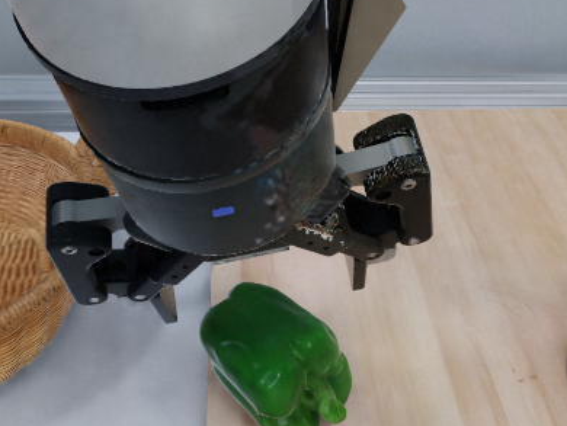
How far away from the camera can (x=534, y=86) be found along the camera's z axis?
871 mm

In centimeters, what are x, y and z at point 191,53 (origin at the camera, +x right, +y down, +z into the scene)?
(-1.9, -3.2, 14.0)

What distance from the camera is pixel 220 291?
458 millimetres

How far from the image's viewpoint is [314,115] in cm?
18.9

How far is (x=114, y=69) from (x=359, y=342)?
31.5cm

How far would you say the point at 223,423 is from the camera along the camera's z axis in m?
0.377

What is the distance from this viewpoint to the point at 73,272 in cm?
26.6

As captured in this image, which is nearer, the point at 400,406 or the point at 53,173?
the point at 400,406

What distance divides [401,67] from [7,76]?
1.606 ft

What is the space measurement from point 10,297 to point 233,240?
30.4 cm

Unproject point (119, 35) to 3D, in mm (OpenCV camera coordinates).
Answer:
(-32, -34, 134)

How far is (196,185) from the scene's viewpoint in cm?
18.2

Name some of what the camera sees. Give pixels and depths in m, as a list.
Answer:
- green bell pepper (247, 351): 0.348 m

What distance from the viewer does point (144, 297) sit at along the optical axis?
0.298 metres

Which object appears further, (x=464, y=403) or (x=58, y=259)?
(x=464, y=403)

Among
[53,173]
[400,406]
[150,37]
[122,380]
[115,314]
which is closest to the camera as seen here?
[150,37]

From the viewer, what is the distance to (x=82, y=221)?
25.2 centimetres

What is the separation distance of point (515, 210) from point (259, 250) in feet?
1.039
